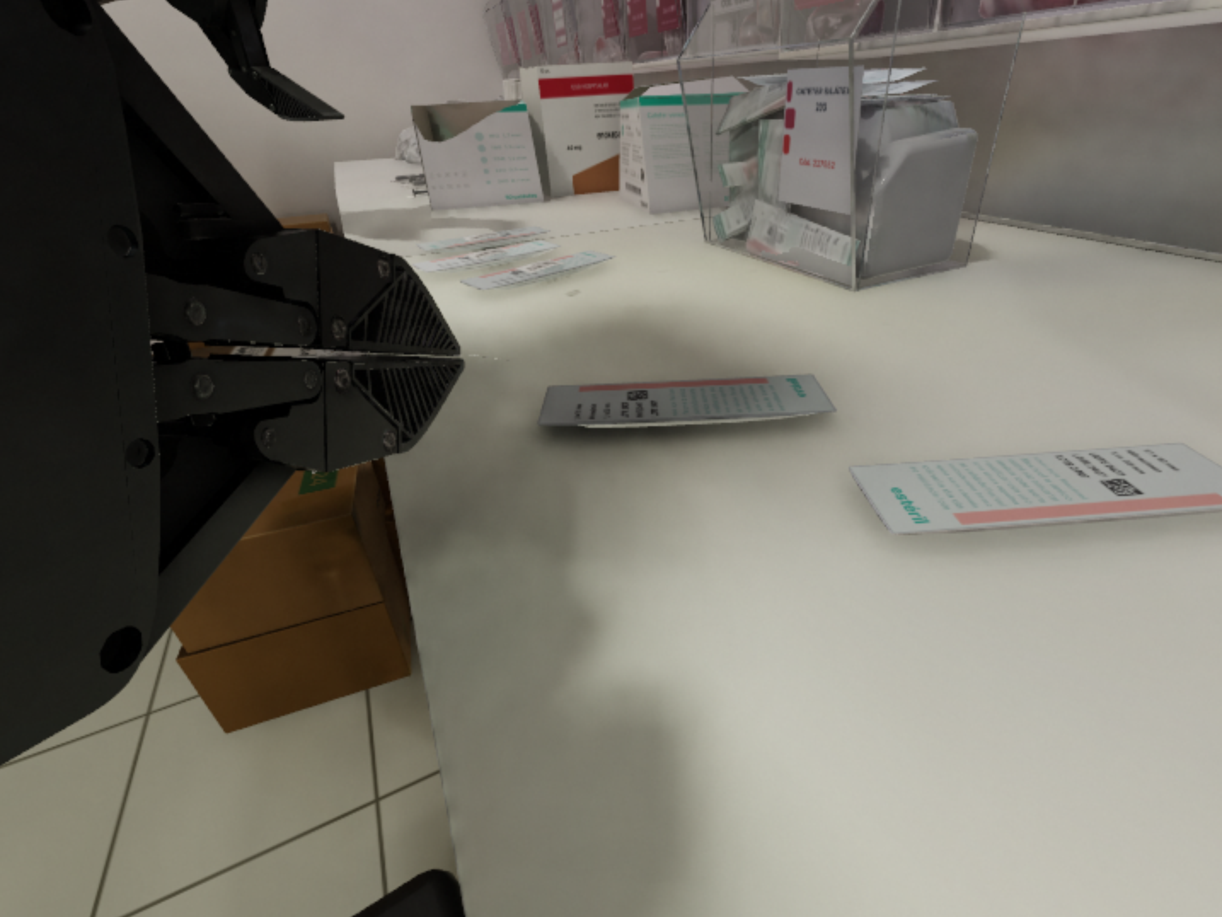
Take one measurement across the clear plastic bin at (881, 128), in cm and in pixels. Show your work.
Actual span: about 23.4 cm
Edges: (694, 29), (1005, 103)
Span in pixels = sqrt((1005 - 694)^2 + (103 - 29)^2) = 320 px
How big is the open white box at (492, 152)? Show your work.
Actual span: about 14.3 cm
Edges: (421, 158), (535, 149)
Span in pixels = sqrt((535 - 421)^2 + (158 - 149)^2) = 114 px
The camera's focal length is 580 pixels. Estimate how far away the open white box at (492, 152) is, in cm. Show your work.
Depth = focal length * actual span / span in pixels = 580 * 14.3 / 114 = 72.8 cm
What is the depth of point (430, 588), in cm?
17.1
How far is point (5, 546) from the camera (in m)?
0.06
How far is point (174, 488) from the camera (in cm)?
9.8
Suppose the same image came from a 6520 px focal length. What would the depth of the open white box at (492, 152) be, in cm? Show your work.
Depth = focal length * actual span / span in pixels = 6520 * 14.3 / 114 = 817.9 cm
